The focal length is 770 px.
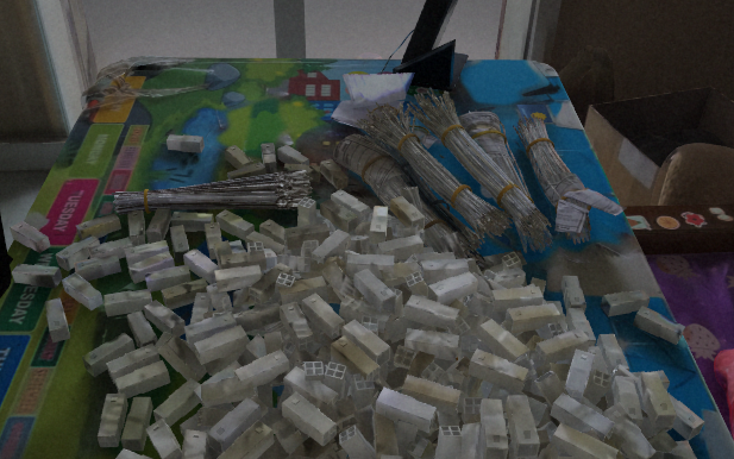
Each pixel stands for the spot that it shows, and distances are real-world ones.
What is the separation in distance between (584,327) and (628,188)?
1127 mm

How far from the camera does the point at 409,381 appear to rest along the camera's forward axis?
0.361 metres

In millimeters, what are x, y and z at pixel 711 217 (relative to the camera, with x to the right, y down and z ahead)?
(425, -15, 954)

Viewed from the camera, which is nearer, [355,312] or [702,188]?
[355,312]

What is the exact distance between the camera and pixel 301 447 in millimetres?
361

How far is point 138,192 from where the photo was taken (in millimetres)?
525

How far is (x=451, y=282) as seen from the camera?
411 millimetres

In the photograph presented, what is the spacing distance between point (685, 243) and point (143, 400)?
0.742 m

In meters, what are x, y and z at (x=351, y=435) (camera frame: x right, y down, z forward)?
(-0.007, 0.093, 0.350)

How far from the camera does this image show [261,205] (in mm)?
526

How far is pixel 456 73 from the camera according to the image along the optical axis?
2.292 feet

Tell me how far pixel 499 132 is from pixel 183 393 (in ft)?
1.000

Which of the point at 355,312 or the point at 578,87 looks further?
the point at 578,87

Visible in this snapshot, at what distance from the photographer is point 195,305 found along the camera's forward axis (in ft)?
1.468

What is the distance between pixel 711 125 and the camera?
1.665 m

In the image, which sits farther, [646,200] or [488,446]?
[646,200]

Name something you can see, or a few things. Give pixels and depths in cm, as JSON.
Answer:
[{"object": "heaped white connector", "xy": [590, 419], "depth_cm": 34.1}, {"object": "loose white connector", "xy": [629, 305], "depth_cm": 45.8}]

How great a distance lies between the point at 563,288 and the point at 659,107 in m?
1.296
